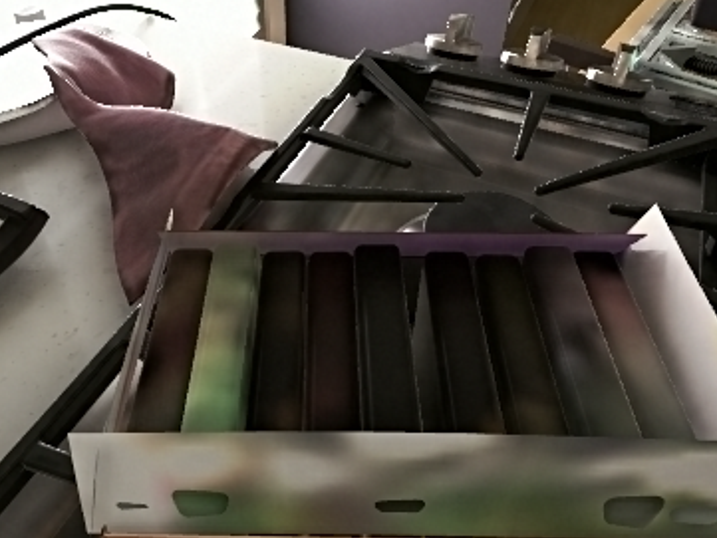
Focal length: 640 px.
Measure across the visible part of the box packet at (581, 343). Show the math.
Actual span: about 1.4 cm
Opposite edges: (548, 356), (603, 335)
Span in pixels = sqrt((603 - 548)^2 + (356 - 335)^2) = 59 px
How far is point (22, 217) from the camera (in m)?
0.40
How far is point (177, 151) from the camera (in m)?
0.38
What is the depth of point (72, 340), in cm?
36.4
